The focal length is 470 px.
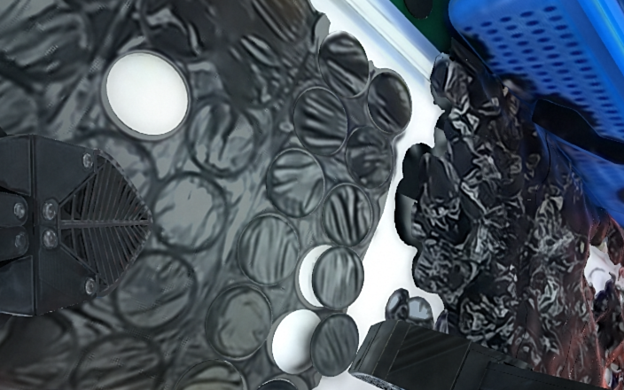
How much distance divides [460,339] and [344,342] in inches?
5.05

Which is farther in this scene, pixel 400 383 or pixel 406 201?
pixel 406 201

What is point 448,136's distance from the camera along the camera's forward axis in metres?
0.352

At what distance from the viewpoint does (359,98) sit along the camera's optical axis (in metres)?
0.301

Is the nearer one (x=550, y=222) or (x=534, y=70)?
(x=534, y=70)

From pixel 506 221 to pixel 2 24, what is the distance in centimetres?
34.0

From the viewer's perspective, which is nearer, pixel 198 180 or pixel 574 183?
pixel 198 180

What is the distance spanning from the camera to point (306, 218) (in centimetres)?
27.5

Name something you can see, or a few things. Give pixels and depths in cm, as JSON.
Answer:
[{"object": "dark grey disc", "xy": [344, 270], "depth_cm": 28.7}]

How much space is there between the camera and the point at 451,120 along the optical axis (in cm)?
35.4

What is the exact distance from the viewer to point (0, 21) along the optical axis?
0.637ft

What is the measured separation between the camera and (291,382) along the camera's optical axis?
0.266 meters

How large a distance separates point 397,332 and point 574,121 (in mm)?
280

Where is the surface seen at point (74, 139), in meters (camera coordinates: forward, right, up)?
(0.207, -0.103, 0.024)

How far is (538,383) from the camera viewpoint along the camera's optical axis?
138mm

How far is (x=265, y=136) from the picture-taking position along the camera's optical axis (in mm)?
261

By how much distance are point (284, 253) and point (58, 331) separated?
118 millimetres

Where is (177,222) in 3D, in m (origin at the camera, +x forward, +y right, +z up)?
(0.231, -0.066, -0.014)
